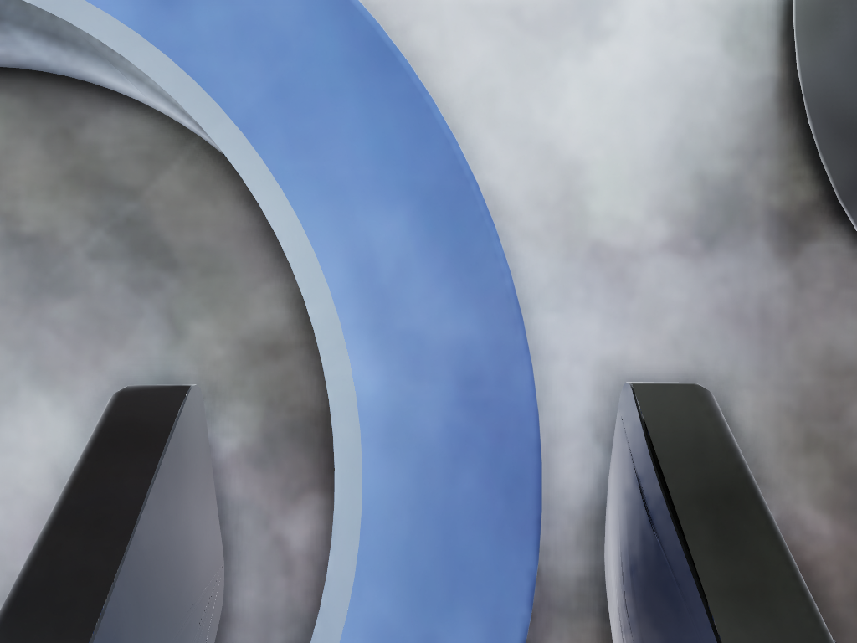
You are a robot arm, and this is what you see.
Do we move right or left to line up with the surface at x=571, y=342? right
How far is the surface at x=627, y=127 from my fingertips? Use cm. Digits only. 4.2
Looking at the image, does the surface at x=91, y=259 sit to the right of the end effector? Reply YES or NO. NO
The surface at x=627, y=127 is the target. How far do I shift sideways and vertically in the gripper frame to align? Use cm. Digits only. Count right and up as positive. (2.1, 2.1)
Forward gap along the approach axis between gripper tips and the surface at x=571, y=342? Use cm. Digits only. 1.8
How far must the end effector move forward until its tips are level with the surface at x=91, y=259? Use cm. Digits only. 2.3
